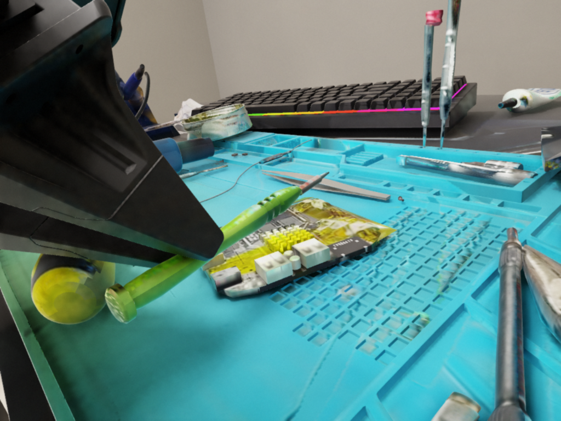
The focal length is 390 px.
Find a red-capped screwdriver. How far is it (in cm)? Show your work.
Location: (436, 16)
Endpoints: (422, 144), (434, 9)
Size in pixels = sqrt((434 - 422)^2 + (144 - 9)^2) = 136 px
Actual size ≈ 9.8 cm
Distance from the camera = focal length * actual size / size in pixels = 390 * 9.8 / 136 = 28.1 cm
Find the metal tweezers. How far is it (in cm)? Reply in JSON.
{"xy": [329, 186], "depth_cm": 28.6}
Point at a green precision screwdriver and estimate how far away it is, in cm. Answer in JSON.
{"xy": [153, 285], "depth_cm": 12.0}
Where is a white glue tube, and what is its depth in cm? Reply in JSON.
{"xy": [542, 96], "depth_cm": 43.7}
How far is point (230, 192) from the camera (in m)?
0.314
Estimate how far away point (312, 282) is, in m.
0.177
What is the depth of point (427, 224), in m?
0.215
